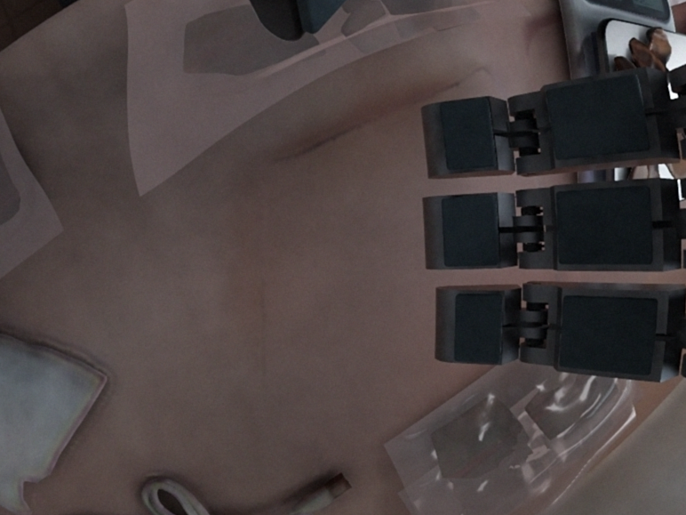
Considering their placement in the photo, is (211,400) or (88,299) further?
(211,400)

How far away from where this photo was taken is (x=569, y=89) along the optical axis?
0.359 feet

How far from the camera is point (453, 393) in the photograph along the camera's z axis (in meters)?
0.263

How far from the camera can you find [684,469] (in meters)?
0.310

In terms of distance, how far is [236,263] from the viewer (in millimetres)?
199

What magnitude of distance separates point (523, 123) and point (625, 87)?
38mm

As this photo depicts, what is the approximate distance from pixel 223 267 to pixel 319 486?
153mm

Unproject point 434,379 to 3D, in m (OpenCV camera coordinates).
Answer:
(0.057, 0.075, 0.254)

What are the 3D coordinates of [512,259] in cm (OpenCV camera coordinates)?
(5.6, 0.1, 13.5)

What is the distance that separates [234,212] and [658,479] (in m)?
0.472

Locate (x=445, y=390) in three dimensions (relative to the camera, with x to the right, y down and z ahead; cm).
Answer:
(6.6, 8.5, 26.0)

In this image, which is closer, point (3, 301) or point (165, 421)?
point (3, 301)

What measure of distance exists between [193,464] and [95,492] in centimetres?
7.1

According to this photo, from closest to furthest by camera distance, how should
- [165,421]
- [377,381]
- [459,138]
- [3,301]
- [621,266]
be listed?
1. [621,266]
2. [459,138]
3. [3,301]
4. [165,421]
5. [377,381]

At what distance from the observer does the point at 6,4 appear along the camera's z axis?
1.750 ft

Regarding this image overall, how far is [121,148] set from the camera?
0.169m

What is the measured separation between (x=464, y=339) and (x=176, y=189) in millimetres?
137

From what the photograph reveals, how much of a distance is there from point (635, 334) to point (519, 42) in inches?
7.20

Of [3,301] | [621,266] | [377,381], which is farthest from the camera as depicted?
[377,381]

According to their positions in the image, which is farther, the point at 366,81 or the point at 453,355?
the point at 366,81

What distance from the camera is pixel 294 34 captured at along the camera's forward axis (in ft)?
0.332

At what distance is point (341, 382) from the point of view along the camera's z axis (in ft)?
0.769

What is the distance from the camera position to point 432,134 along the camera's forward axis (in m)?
0.135
